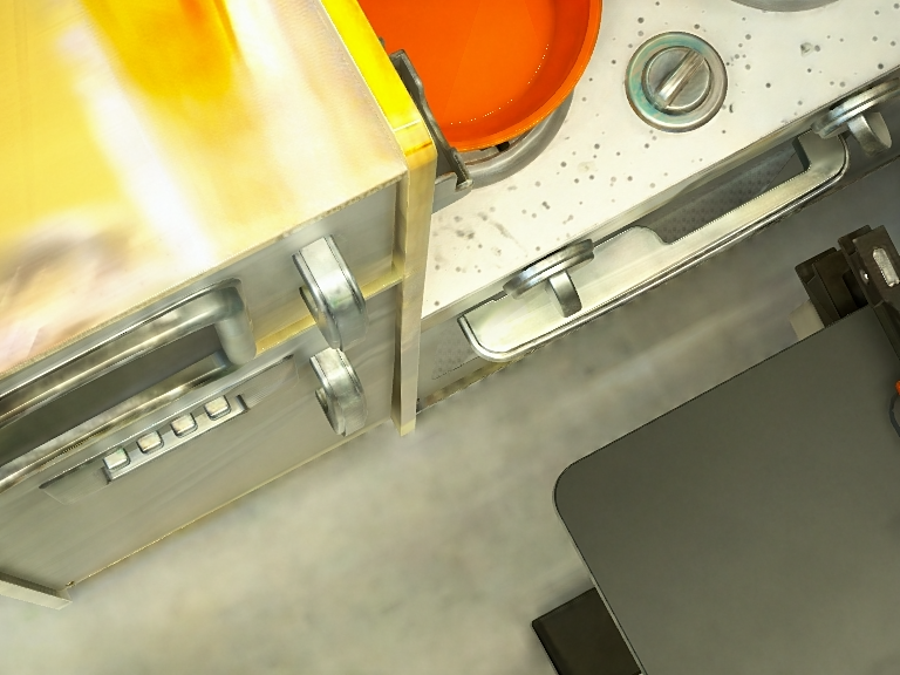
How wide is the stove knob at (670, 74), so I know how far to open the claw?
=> 0.04 m
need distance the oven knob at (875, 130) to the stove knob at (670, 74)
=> 0.13 m
